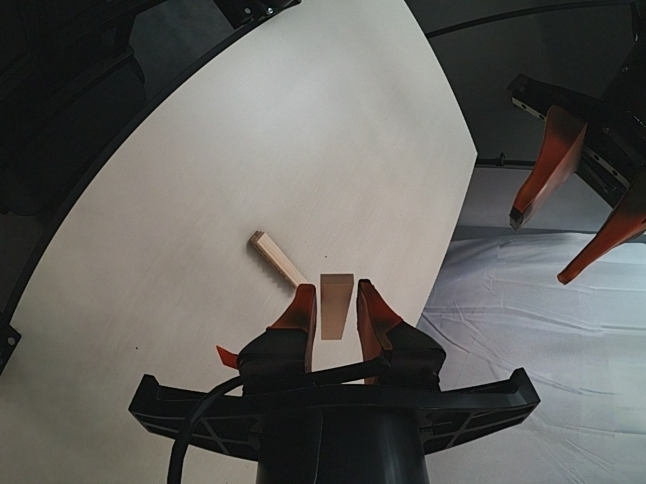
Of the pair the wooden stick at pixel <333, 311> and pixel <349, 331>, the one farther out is pixel <349, 331>.
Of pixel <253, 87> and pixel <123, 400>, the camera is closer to pixel <123, 400>.
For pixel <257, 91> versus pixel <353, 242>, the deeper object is pixel <353, 242>.
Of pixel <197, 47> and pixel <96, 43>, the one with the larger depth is pixel <197, 47>.
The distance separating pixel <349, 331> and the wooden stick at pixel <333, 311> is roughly 37.7 cm.
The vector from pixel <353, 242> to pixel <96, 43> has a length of 77.2 cm.
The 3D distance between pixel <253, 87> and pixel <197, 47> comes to 90.9 cm.
